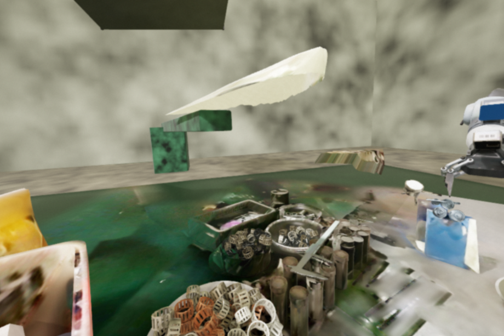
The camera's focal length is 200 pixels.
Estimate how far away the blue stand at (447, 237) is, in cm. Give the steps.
Actual size ~ 20.9 cm
Opposite edges: (447, 198), (447, 263)
Size in the image = 263 - 198 = 65 px
Depth = focal length * actual size / size in the image = 200 * 20.9 / 65 = 64.3 cm
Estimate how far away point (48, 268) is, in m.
0.248
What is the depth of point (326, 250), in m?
0.588
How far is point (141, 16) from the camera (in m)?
0.829
